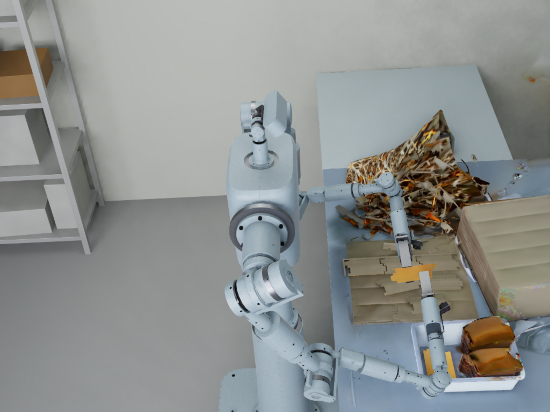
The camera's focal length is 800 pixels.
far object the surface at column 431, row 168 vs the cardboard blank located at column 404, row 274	The surface at column 431, row 168.
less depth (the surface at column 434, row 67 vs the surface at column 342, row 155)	The surface at column 342, row 155.
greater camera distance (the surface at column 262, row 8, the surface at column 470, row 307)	The surface at column 262, row 8.
